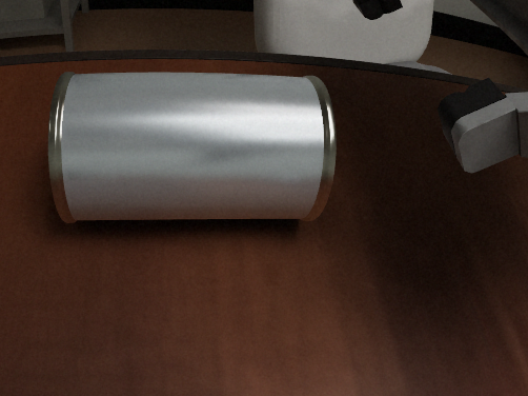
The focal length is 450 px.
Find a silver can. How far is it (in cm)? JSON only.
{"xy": [205, 144], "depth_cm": 13.3}
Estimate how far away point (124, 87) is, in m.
0.134
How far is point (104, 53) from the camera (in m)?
0.246
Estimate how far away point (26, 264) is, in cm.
15.4
